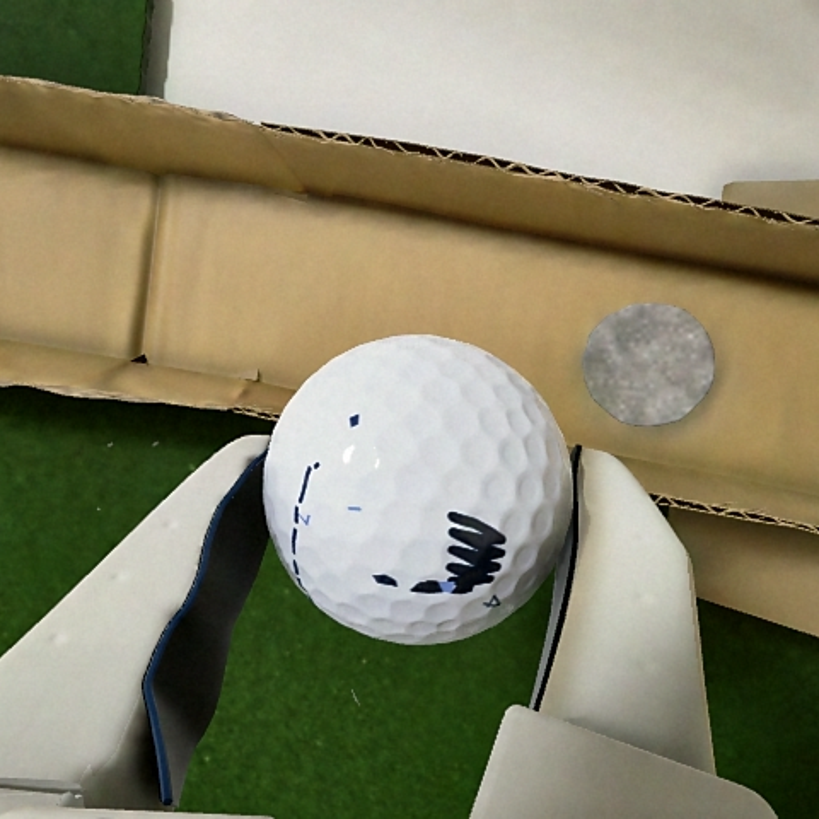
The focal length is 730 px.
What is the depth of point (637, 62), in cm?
19.4
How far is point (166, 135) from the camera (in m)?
0.17
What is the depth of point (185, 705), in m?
0.08
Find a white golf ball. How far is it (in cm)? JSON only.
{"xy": [403, 519], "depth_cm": 8.4}
